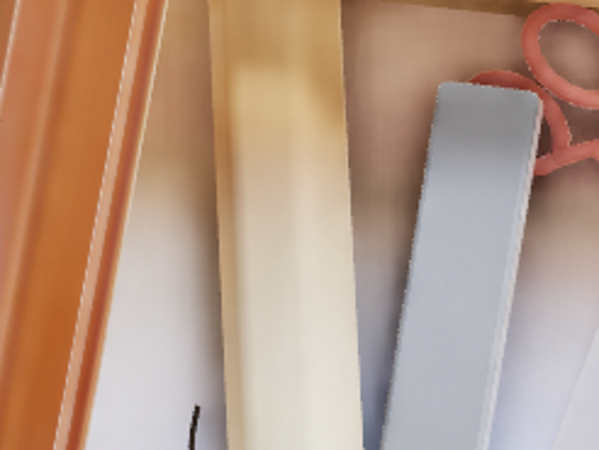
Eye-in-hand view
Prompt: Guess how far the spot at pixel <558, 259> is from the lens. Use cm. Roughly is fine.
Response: 38 cm

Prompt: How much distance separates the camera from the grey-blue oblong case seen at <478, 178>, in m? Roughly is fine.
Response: 0.37 m

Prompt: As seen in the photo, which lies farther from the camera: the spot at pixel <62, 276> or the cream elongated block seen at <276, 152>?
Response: the cream elongated block seen at <276, 152>

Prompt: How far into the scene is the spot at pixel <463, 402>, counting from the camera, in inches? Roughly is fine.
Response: 14 in

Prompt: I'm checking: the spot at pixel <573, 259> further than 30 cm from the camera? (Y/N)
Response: Y

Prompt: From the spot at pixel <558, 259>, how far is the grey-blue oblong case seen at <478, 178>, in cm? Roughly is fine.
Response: 3 cm

